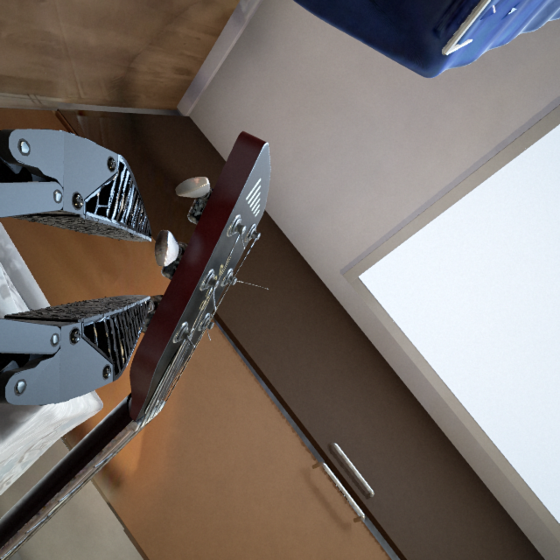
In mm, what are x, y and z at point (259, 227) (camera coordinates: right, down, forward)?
(-73, -187, 1430)

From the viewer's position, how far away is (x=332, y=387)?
119.0cm

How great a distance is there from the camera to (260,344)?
43.05 inches

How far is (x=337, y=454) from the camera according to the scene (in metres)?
1.047

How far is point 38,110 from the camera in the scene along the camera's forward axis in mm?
1058

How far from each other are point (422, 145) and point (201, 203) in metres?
1.143

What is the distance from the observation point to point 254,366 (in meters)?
1.048

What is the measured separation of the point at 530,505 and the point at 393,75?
1.465 metres

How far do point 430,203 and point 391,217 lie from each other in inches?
5.02

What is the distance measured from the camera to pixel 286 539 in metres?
0.855

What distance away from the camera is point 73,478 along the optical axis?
0.826ft

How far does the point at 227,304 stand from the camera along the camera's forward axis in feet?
3.605

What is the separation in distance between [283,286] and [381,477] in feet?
2.034

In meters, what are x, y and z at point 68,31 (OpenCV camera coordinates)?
(-0.525, -0.618, 1.004)

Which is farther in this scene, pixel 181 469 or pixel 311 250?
pixel 311 250

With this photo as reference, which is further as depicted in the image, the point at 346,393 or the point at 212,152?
the point at 212,152

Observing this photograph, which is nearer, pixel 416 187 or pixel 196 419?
pixel 196 419

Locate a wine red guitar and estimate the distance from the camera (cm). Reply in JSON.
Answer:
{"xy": [197, 280], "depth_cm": 22.6}
